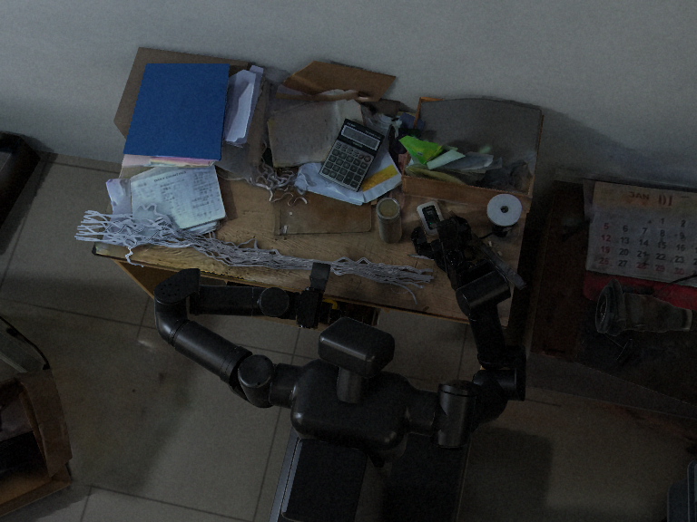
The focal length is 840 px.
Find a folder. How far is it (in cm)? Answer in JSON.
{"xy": [195, 109], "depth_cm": 233.8}
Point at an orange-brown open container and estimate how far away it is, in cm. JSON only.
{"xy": [451, 193], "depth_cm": 233.1}
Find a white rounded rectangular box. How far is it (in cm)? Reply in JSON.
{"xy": [431, 217], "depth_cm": 235.3}
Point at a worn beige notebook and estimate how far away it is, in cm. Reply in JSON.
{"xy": [304, 137], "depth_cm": 246.9}
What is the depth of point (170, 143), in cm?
231.5
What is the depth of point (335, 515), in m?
1.66
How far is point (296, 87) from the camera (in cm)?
245.9
